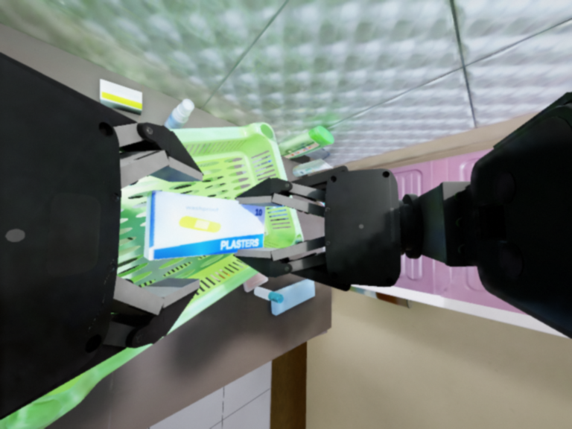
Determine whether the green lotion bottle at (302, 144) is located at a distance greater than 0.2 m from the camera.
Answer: Yes
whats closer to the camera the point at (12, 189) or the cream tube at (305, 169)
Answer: point at (12, 189)
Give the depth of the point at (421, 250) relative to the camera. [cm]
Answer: 13.1
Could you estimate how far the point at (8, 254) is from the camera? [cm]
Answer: 4.3
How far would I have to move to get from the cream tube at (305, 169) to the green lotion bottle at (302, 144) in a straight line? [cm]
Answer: 8.3
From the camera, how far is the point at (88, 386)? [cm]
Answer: 15.0
